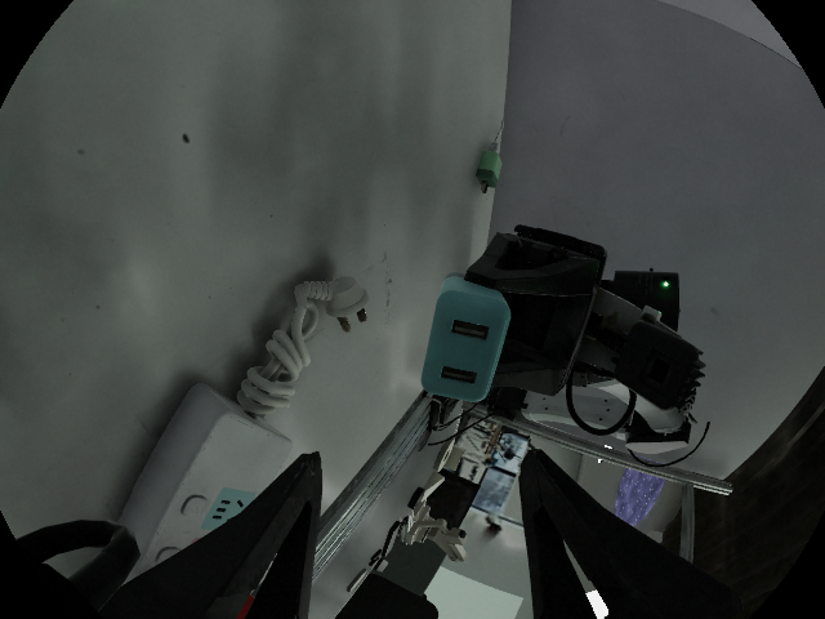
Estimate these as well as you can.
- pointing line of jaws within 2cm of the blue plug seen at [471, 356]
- no
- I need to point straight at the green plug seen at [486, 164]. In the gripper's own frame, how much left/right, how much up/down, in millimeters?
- It's 105mm right and 97mm up.
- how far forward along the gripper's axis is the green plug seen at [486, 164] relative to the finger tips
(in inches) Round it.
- It's 16in.
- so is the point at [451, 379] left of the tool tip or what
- no
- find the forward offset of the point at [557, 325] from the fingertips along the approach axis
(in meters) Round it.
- Approx. 0.09m.
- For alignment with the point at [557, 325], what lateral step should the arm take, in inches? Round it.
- Something like 3in right.
